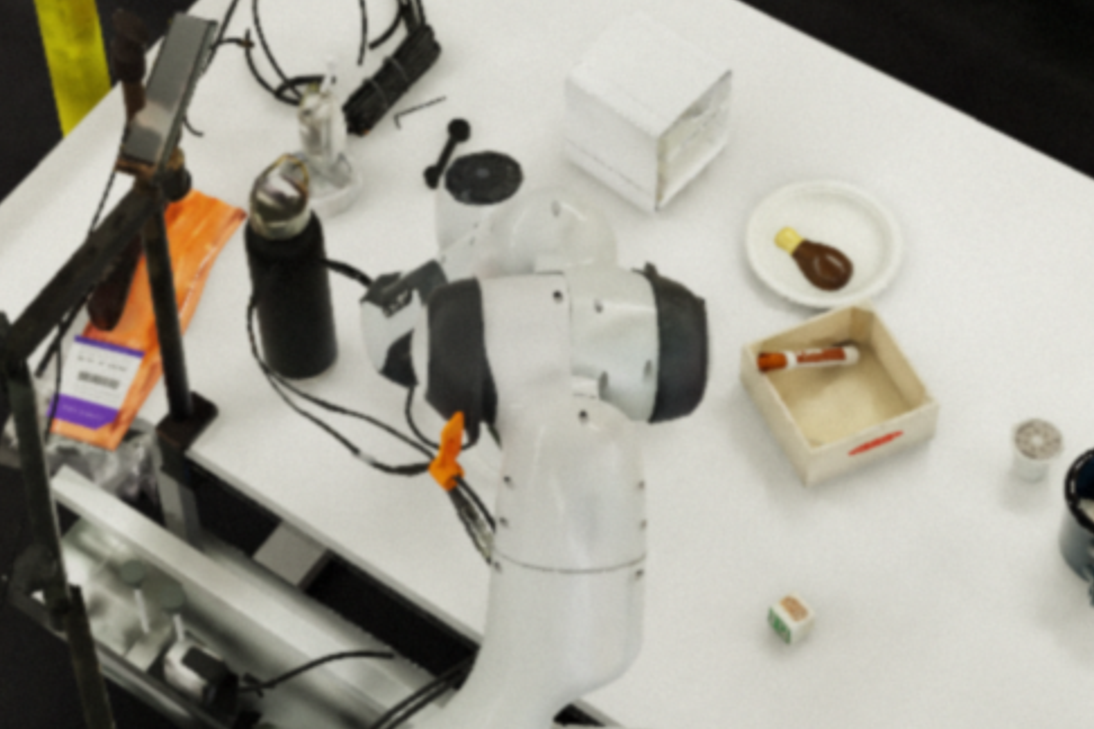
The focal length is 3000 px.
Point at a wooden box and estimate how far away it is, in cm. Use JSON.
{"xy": [865, 399], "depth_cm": 282.7}
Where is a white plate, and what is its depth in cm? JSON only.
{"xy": [867, 223], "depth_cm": 295.1}
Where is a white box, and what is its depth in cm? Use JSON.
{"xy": [642, 84], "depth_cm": 290.9}
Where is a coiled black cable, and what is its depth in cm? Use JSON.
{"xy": [359, 124], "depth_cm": 306.6}
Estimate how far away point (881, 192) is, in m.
2.98
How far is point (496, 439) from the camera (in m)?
2.84
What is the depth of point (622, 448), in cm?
209.1
